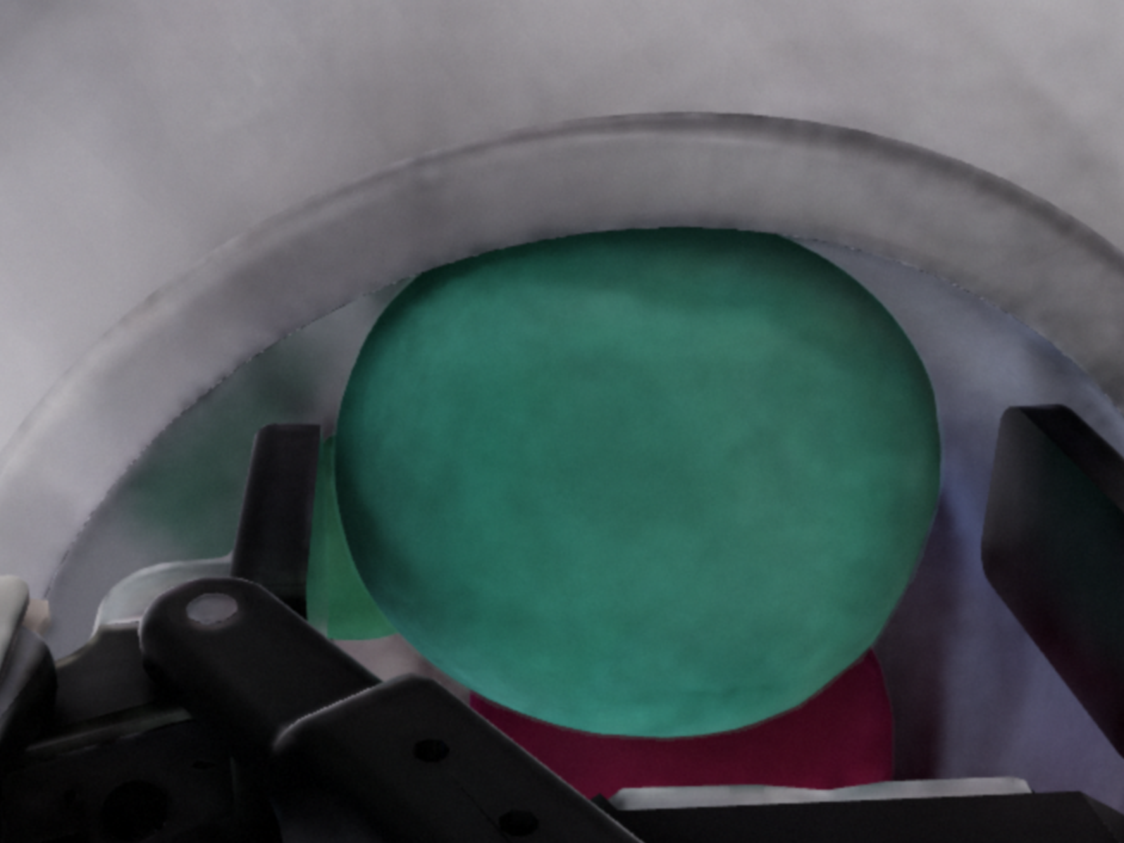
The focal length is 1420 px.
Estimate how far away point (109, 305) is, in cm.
14.1
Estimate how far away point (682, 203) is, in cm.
14.0
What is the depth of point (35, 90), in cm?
13.1
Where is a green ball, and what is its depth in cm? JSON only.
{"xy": [691, 455], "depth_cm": 13.5}
